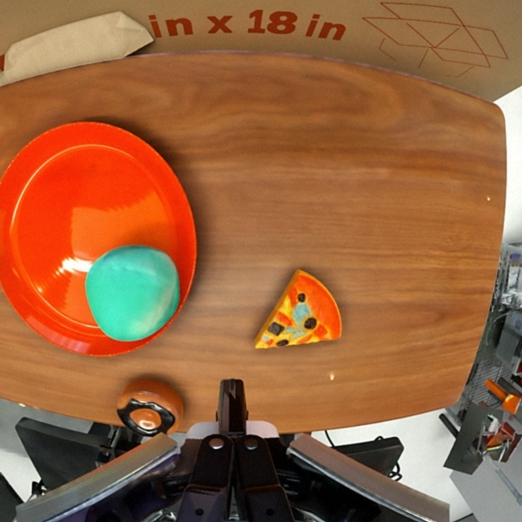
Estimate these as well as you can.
TCP lateral offset to the doughnut toy at pixel column 150, row 415 ... left 7.0 cm
lateral correction for the pizza slice toy at pixel column 307, row 320 ... right 5.8 cm
pixel column 339, row 294 fingertip range ... 13.6 cm
remaining TCP advance to the doughnut toy at pixel column 150, row 415 ... 7.9 cm
the beige strip at pixel column 34, row 59 left-right offset from the gripper axis ... left 16.7 cm
left or right from the gripper to the green ball toy at pixel column 140, row 277 ... left
pixel column 12, row 391 offset from fingertips ... left 25.1 cm, then down 12.0 cm, then forward 10.4 cm
